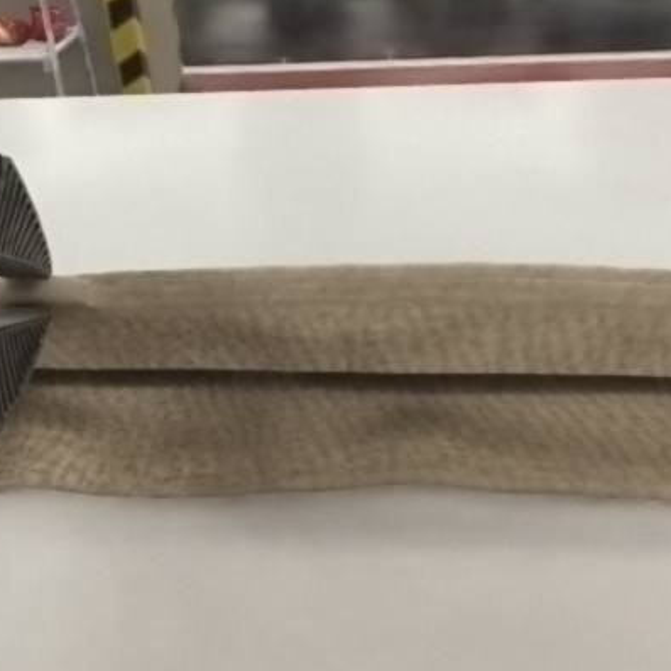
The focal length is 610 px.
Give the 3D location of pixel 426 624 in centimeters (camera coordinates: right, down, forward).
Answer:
(2.6, 8.5, 19.4)

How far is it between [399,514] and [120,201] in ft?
0.837

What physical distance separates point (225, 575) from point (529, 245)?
0.761 feet

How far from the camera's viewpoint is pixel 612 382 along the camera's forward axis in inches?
10.30

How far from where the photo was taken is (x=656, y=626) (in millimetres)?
198

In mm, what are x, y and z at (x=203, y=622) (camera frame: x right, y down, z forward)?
(-40, 86, 190)

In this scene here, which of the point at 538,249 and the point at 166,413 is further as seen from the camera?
the point at 538,249

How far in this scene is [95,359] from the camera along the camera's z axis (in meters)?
0.222

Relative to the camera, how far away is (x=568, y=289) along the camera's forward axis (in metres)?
0.212

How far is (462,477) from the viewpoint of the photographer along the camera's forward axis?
0.226m

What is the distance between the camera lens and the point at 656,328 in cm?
22.2

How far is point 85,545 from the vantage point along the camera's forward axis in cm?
20.5

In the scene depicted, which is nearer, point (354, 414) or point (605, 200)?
point (354, 414)

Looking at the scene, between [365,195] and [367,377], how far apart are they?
0.155 m

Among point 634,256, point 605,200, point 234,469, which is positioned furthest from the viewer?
point 605,200

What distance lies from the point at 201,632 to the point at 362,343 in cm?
10.5

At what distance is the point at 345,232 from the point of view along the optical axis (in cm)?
34.4

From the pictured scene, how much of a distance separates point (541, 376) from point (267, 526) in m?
0.128

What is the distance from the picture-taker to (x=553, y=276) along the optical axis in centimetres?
20.9

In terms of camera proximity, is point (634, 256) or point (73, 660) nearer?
point (73, 660)

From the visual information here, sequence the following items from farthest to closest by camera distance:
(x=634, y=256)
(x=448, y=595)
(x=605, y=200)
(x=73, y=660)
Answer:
(x=605, y=200) → (x=634, y=256) → (x=448, y=595) → (x=73, y=660)

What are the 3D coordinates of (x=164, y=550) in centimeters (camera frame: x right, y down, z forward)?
(-5.7, 7.1, 20.5)
